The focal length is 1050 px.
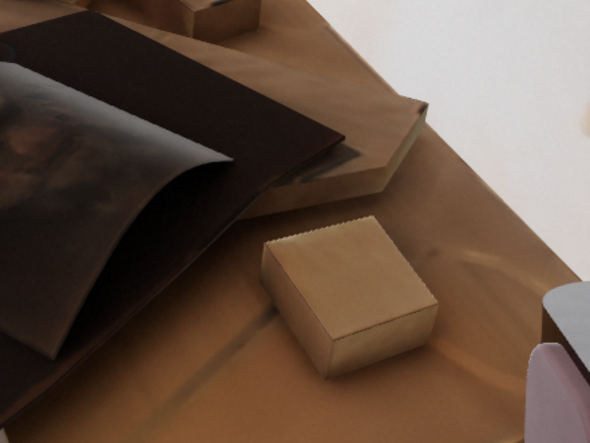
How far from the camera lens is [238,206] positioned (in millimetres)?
373

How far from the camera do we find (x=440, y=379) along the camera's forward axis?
1.193ft

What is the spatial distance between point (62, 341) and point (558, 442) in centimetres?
21.8

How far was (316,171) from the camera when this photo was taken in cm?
39.9

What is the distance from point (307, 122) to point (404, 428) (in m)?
0.13

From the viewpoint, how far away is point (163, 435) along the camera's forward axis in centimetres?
33.3

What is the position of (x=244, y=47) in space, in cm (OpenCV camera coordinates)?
(-2.4, -8.3, 49.5)

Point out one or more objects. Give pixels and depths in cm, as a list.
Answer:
- small wood block [347, 269]: 36.7 cm

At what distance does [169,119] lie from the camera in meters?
0.40

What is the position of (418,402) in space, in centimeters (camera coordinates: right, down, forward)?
(4.0, 5.9, 35.5)

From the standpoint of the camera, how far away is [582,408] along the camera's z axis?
11.5 cm

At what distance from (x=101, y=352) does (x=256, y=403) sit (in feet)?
0.18

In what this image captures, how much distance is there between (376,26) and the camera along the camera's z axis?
1.46 metres

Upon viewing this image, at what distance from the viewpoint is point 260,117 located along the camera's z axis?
0.41 metres
